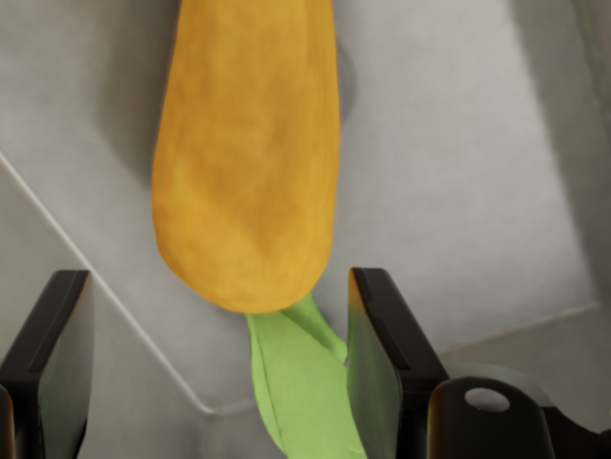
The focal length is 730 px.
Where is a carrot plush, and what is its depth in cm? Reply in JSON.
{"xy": [280, 164], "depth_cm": 13.9}
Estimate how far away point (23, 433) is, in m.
0.09
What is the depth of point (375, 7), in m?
0.16
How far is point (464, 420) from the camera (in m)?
0.07
